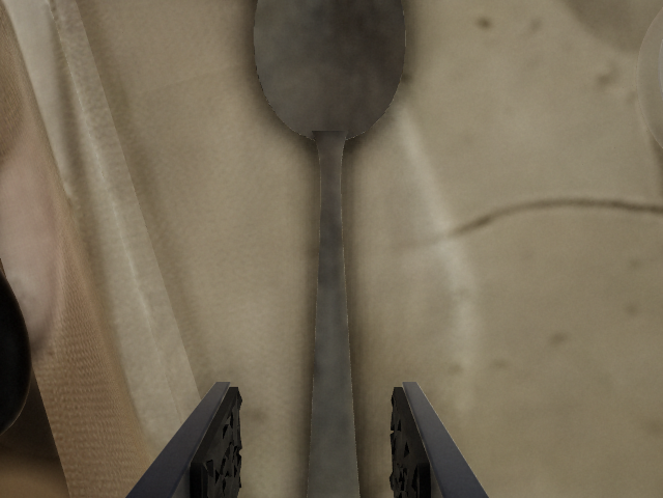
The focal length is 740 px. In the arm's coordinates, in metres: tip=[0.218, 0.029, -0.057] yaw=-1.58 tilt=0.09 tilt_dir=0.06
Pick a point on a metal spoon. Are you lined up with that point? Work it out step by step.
Metal spoon: at (311, 72)
Spot straight below the gripper: (317, 423)
Error right in the image ≈ -0.002 m
Error up in the image ≈ 0.093 m
Image right, in the arm's axes = (cos(yaw), sin(yaw)) = (cos(-1.58), sin(-1.58)) = (-0.009, -1.000)
Image up, in the arm's axes = (-sin(yaw), cos(yaw)) = (1.000, -0.009)
Move = error right × image right + error up × image up = -0.002 × (-0.009, -1.000) + 0.093 × (1.000, -0.009) = (0.093, 0.001) m
Goal = tip + move = (0.218, 0.029) + (0.093, 0.001) = (0.311, 0.030) m
Distance to move = √(0.093² + 0.001²) = 0.093 m
Lined up (within 0.02 m)? 0.093 ≥ 0.02, so no
